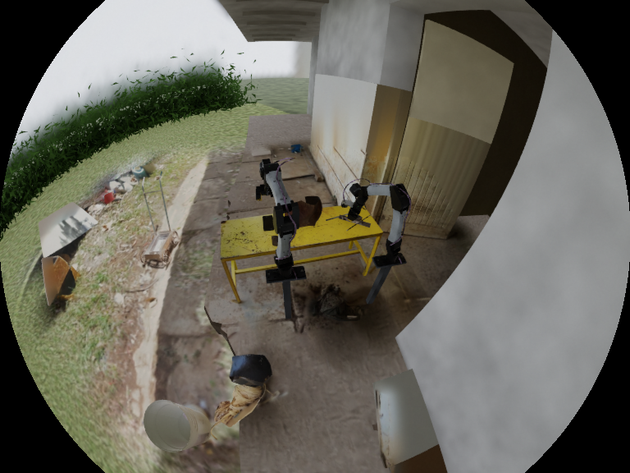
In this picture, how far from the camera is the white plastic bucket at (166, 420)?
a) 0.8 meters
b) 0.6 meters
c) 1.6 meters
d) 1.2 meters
a
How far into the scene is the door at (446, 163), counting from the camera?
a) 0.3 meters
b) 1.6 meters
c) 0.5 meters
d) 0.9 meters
b
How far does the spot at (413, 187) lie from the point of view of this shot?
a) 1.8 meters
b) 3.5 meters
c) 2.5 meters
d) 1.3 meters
a
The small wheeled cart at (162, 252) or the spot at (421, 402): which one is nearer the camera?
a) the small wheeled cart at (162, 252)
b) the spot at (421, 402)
b
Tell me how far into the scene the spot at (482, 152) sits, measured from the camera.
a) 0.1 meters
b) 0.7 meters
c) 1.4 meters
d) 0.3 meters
c
